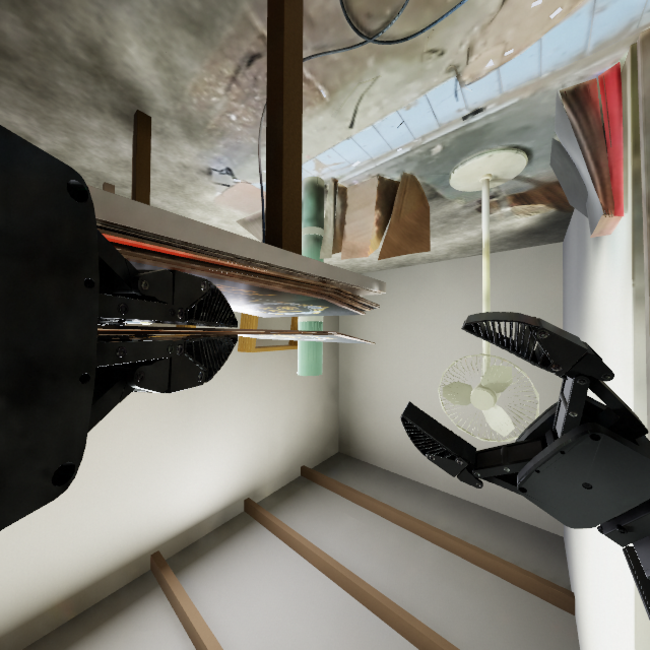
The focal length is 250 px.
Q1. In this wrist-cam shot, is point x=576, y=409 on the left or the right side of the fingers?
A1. The answer is right.

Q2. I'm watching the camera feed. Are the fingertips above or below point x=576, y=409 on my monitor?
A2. The fingertips appear above point x=576, y=409 in the frame.

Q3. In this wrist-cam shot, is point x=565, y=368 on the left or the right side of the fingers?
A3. The answer is right.

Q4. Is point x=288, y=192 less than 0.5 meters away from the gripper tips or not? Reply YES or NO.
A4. YES

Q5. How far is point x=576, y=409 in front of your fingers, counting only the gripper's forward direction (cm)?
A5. Roughly 1.1 centimeters ahead of the tips.

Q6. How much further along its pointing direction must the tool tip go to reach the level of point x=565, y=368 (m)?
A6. 0.006 meters or so.

